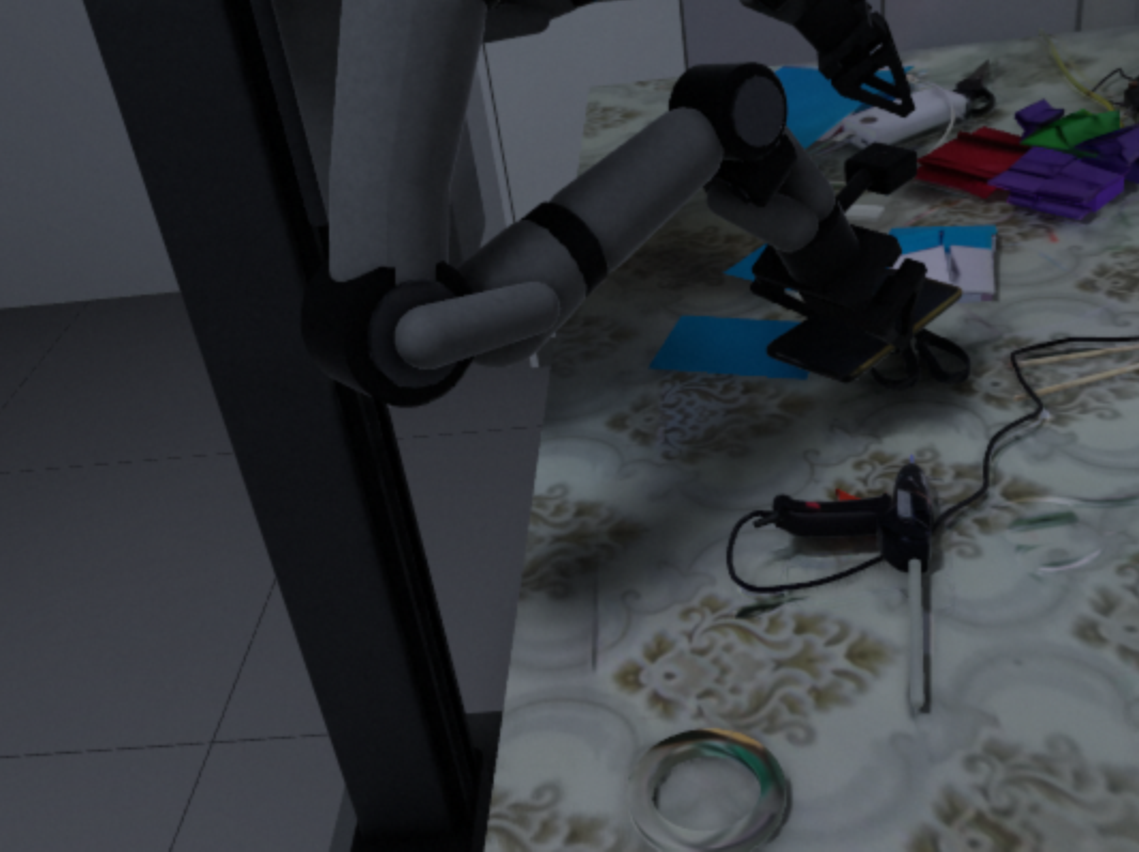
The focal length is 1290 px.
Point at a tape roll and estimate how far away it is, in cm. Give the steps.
Position in the image: (695, 748)
Edges: (628, 790), (785, 790)
Size in pixels = 785 − 628 = 157 px
Actual size ≈ 9.2 cm
Depth = focal length × actual size / size in pixels = 1290 × 9.2 / 157 = 75.6 cm
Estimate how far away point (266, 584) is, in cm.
222.7
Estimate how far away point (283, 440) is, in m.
1.081
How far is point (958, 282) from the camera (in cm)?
123.3
